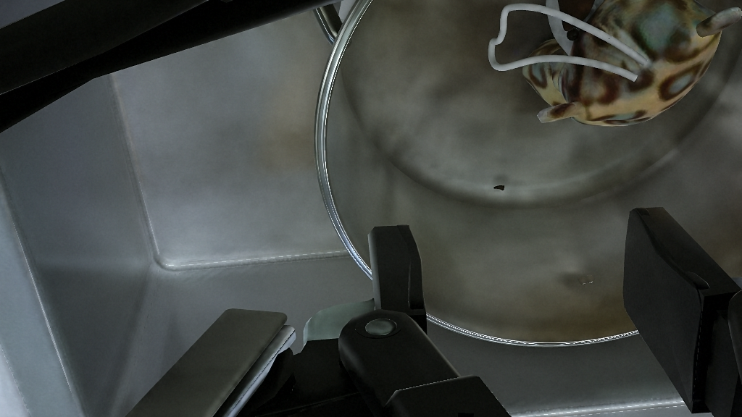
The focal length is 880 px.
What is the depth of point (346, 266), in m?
0.29
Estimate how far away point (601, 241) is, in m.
0.26
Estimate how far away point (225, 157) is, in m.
0.27
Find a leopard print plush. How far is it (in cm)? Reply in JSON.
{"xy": [634, 59], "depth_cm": 19.4}
